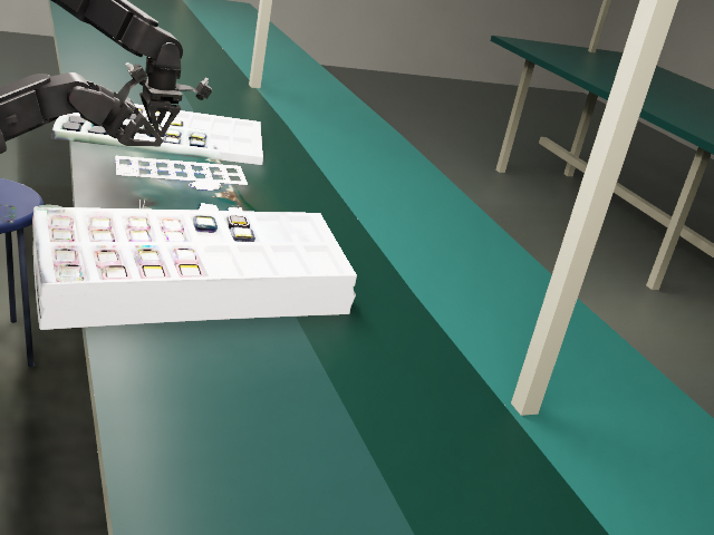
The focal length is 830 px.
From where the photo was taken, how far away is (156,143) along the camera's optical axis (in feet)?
5.271

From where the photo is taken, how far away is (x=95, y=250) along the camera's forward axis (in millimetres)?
1289

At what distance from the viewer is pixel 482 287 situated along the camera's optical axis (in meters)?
1.604

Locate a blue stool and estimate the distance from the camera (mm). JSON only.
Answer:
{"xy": [15, 210], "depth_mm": 2153}

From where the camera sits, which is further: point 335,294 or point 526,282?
point 526,282

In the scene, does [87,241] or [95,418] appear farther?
[87,241]

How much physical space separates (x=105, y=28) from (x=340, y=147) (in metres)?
0.746

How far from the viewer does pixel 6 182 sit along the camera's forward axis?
229.9 cm

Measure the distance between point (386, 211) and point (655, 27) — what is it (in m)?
0.943

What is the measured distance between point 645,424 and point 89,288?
85.5 cm

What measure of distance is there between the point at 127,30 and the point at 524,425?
1.081 meters

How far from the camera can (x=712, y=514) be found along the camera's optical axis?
43.25 inches

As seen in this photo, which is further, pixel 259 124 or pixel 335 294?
pixel 259 124

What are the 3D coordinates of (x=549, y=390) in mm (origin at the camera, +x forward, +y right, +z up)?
(1304, 302, -194)

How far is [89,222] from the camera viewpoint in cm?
137.3

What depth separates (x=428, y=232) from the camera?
1805 millimetres

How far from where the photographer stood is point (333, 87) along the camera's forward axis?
281.8 cm

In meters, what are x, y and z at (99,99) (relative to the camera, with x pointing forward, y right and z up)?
(1.516, -0.469, 0.306)
